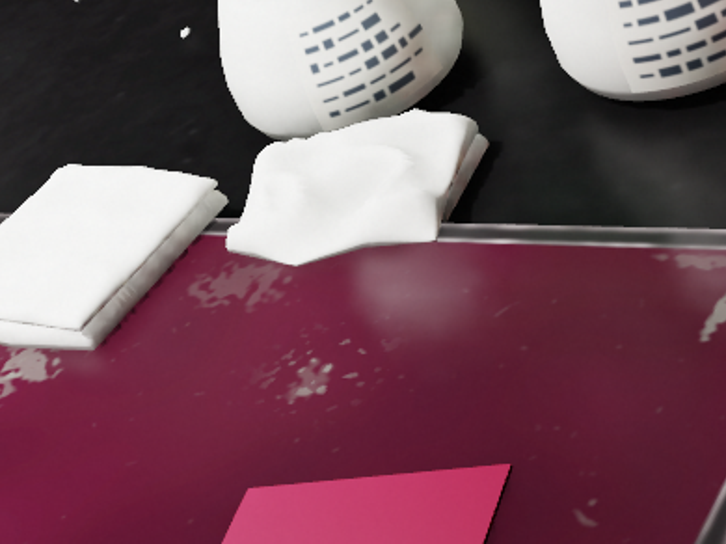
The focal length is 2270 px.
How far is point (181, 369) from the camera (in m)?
0.406
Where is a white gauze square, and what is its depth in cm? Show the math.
Position in the image: (358, 164)
Endpoints: (246, 206), (459, 169)
Apparent size = sqrt((459 - 246)^2 + (206 - 169)^2) = 216 px
Actual size: about 4.2 cm
Depth = focal length * actual size / apparent size = 2270 * 4.2 / 216 = 44.1 cm
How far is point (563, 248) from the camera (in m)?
0.385
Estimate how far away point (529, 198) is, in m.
0.410
